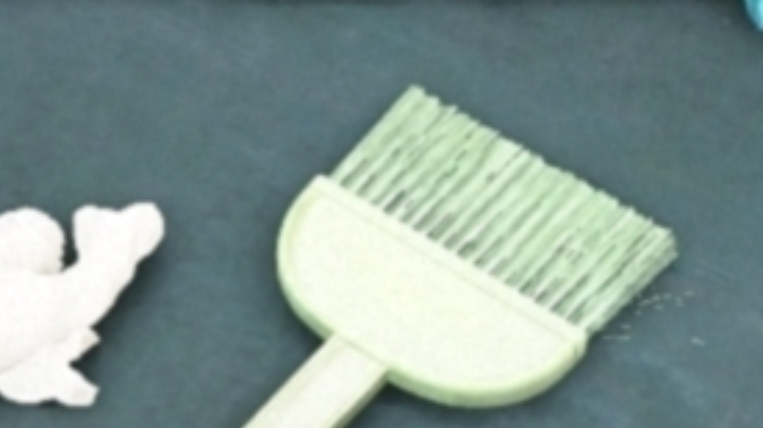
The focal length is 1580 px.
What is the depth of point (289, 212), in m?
0.57
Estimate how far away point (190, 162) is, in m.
0.60
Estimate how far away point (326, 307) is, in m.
0.55
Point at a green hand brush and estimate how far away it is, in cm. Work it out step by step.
Position in the image: (464, 287)
Edges: (280, 231), (471, 408)
Span in pixels = √((471 - 280)² + (408 - 231)²) = 260 px
True span ≈ 9.5 cm
Depth = focal length × true span / span in pixels = 1580 × 9.5 / 260 = 57.7 cm
